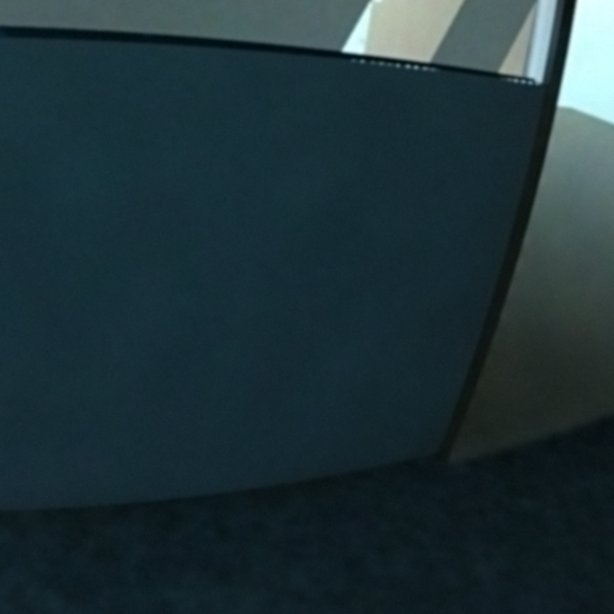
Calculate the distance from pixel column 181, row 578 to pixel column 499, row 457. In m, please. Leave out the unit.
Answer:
1.06
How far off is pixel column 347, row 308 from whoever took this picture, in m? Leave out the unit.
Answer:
1.48
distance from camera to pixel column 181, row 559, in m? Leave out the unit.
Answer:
1.43
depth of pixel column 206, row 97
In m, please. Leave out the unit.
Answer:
1.10
